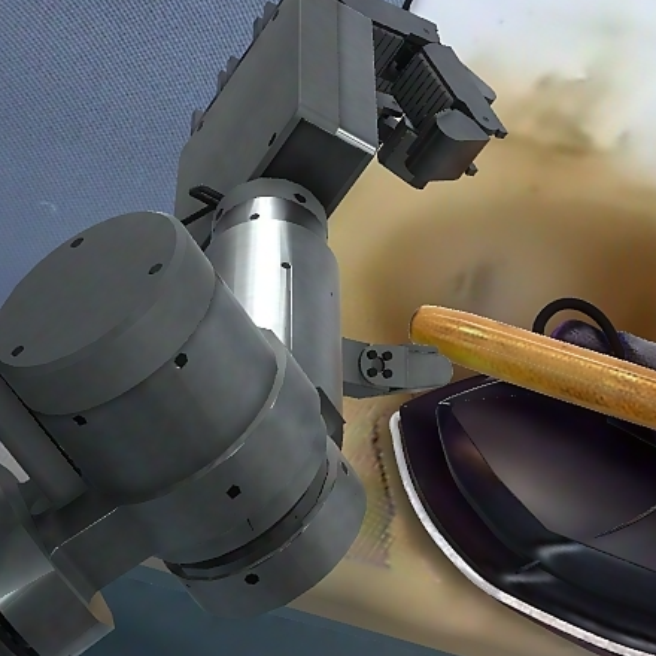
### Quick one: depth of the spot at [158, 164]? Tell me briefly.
Somewhere near 47.7 in.

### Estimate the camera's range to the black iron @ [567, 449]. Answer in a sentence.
Its depth is about 40.5 in.

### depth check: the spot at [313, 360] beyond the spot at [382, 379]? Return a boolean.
False

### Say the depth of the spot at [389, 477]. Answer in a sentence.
It's 42.8 in away.

